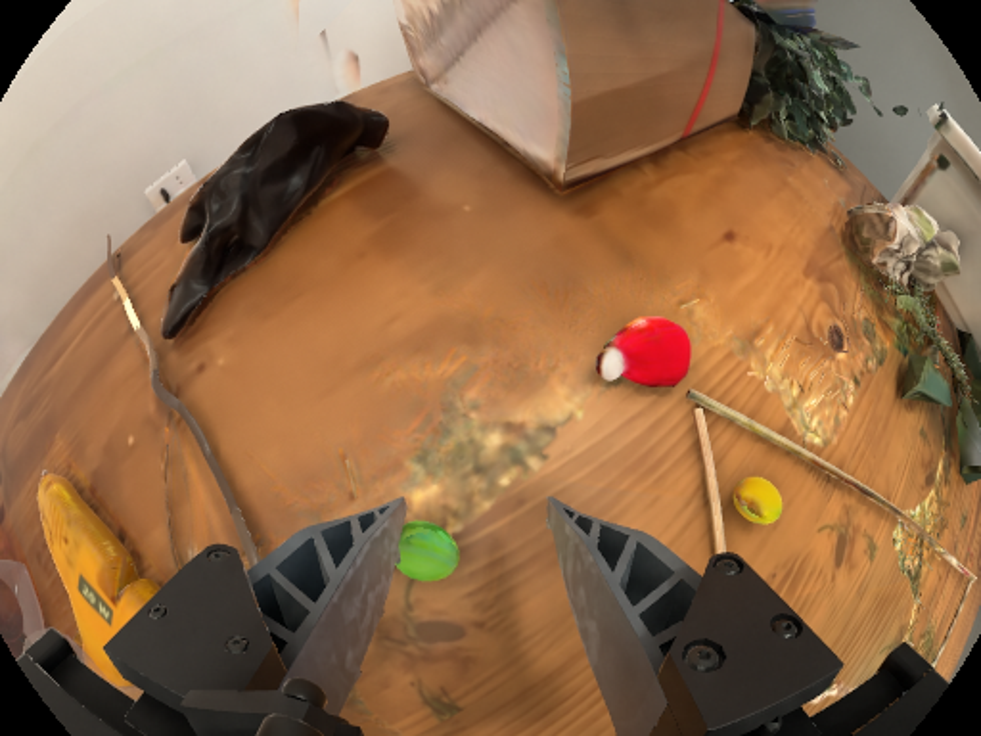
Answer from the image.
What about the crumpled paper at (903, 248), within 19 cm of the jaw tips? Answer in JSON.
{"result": false}
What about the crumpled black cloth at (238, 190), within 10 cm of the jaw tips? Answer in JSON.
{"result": false}
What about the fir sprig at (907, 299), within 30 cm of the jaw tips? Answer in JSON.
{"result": false}
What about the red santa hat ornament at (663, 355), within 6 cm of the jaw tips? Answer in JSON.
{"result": false}
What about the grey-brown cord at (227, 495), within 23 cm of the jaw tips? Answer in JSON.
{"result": true}
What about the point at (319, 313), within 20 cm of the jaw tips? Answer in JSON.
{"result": true}
